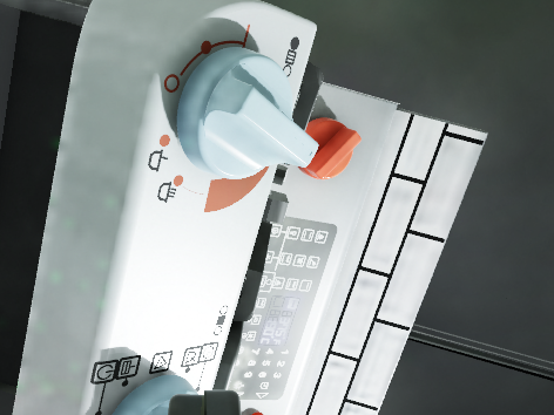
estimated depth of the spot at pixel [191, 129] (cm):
16
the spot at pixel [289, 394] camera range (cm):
44
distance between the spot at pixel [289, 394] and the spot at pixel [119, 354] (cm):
30
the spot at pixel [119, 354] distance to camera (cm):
17
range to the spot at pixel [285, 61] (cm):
18
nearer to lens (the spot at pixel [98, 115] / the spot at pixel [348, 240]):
spot at pixel [98, 115]
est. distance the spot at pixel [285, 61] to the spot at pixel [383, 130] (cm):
23
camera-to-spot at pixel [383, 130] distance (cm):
40
